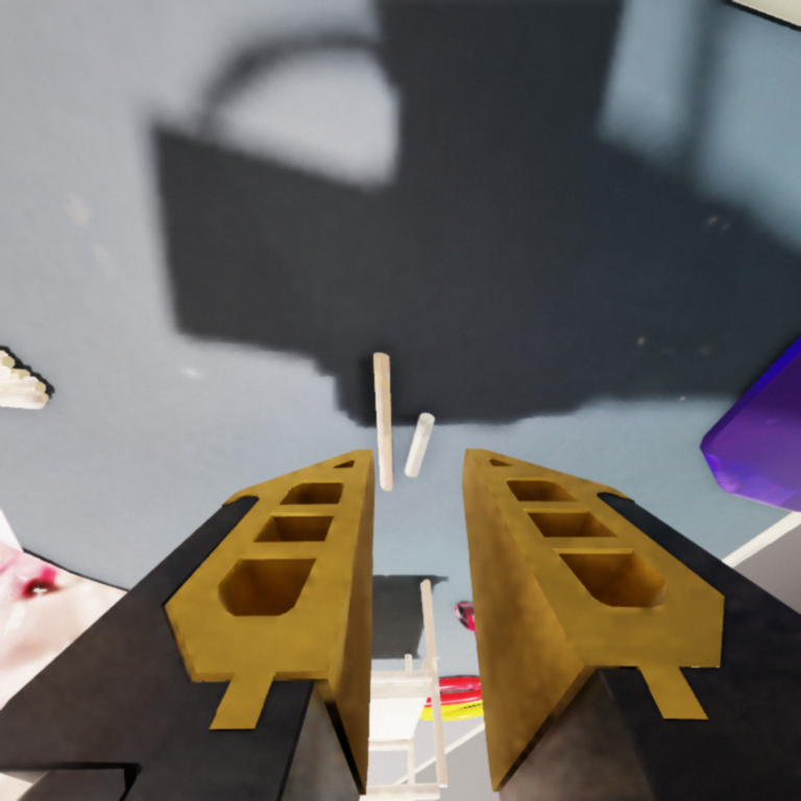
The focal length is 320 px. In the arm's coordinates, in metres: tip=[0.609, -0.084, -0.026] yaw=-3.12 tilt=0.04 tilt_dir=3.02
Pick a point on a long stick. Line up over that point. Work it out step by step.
Long stick: at (381, 418)
Spot straight below the gripper: (408, 376)
Offset right in the image ≈ -0.011 m
Offset up in the image ≈ -0.017 m
Image right, in the arm's axes = (cos(yaw), sin(yaw)) = (cos(-3.12), sin(-3.12)) = (-1.000, -0.022)
Image up, in the arm's axes = (-sin(yaw), cos(yaw)) = (0.022, -1.000)
Move = offset right * image right + offset up * image up = -0.011 * (-1.000, -0.022) + (-0.017) * (0.022, -1.000) = (0.011, 0.017) m
Target = tip + move = (0.609, -0.084) + (0.011, 0.017) = (0.620, -0.067) m
Distance to move = sqrt(0.011^2 + 0.017^2) = 0.02025 m
Lined up before the move (within 0.02 m)? 0.02025 >= 0.02, so no
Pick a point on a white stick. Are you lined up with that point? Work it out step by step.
White stick: at (429, 422)
Spot straight below the gripper: (408, 376)
Offset right in the image ≈ 0.009 m
Offset up in the image ≈ -0.019 m
Image right, in the arm's axes = (cos(yaw), sin(yaw)) = (cos(-3.12), sin(-3.12)) = (-1.000, -0.022)
Image up, in the arm's axes = (-sin(yaw), cos(yaw)) = (0.022, -1.000)
Move = offset right * image right + offset up * image up = 0.009 * (-1.000, -0.022) + (-0.019) * (0.022, -1.000) = (-0.009, 0.019) m
Target = tip + move = (0.609, -0.084) + (-0.009, 0.019) = (0.600, -0.065) m
Distance to move = sqrt((-0.009)^2 + 0.019^2) = 0.021 m
Lined up (within 0.02 m)? 0.021 >= 0.02, so no
